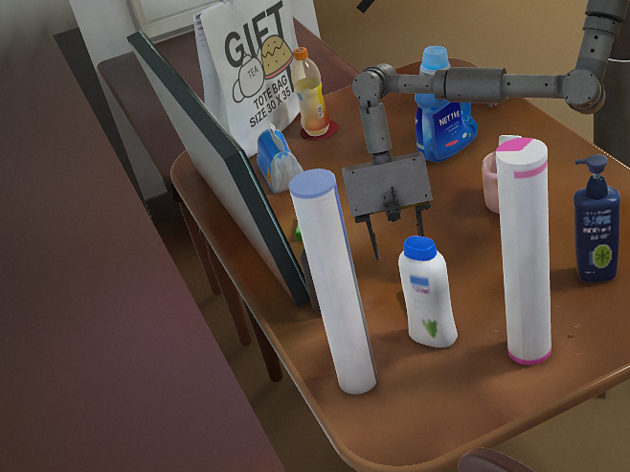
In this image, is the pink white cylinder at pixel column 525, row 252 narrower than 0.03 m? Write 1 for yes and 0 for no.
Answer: 0
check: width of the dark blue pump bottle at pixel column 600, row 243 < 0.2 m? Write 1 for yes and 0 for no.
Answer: 1
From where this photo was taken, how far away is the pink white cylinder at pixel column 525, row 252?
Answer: 1.35 m
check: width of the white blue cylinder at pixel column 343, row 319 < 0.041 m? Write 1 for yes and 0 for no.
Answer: 0
